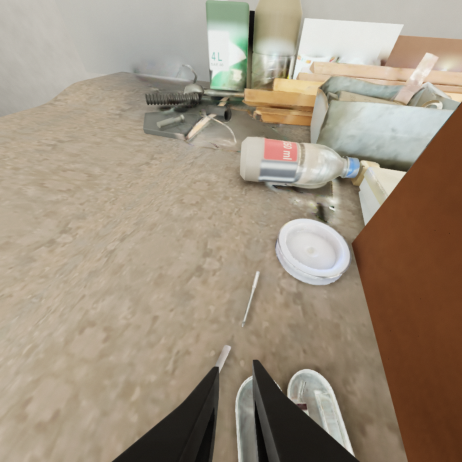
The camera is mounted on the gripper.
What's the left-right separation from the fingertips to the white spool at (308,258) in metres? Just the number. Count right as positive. 0.075
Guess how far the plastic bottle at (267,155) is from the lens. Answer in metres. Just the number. 0.257
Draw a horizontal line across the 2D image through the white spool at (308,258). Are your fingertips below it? yes
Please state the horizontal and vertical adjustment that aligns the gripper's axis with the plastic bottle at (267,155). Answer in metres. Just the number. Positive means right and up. 0.037, 0.166
